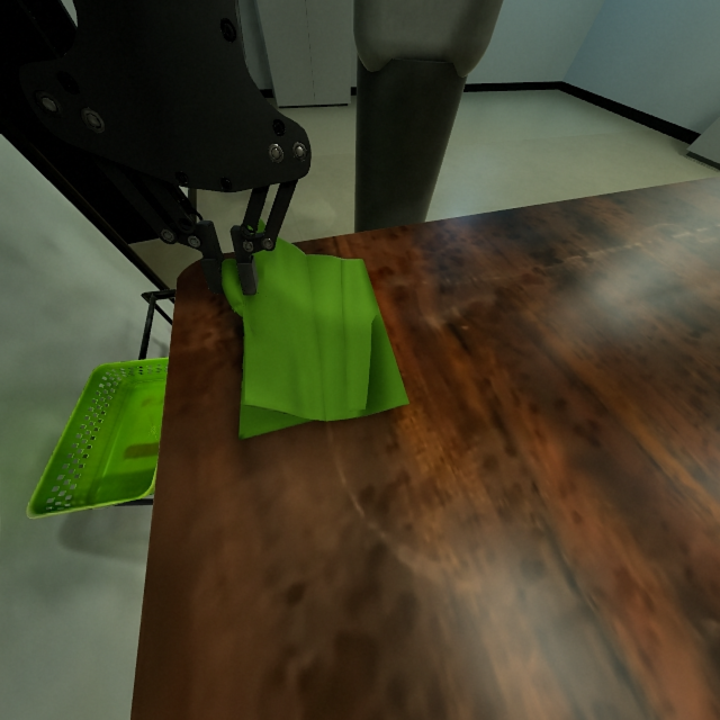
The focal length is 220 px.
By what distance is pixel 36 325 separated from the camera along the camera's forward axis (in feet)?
1.47

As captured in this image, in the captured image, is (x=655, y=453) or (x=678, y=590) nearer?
(x=678, y=590)

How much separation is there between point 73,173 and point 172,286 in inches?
24.43

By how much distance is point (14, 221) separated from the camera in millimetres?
461

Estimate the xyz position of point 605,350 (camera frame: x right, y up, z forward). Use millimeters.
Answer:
(228, 9, 201)

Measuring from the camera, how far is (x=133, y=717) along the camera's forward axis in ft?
0.32

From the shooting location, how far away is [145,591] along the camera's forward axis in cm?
11.5

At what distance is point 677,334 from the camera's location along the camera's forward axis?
214 mm

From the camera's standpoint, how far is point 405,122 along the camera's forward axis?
1.067ft

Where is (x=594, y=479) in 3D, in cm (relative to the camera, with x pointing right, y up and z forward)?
(16.1, -8.2, 14.9)

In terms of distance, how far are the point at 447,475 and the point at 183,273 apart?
1.009ft

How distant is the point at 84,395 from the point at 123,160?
56.0 centimetres

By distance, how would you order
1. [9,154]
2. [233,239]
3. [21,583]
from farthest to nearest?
1. [9,154]
2. [21,583]
3. [233,239]

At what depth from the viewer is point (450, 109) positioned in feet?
1.08

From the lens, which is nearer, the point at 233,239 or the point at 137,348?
the point at 233,239

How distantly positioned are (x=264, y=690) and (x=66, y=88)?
0.826 feet

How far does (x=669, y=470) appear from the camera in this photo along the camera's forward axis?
154 millimetres

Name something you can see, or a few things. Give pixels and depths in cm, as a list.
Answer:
- green cloth (323, 369): 16.8 cm
- green plastic basket (116, 471): 41.7 cm
- black metal rack (149, 295): 64.7 cm
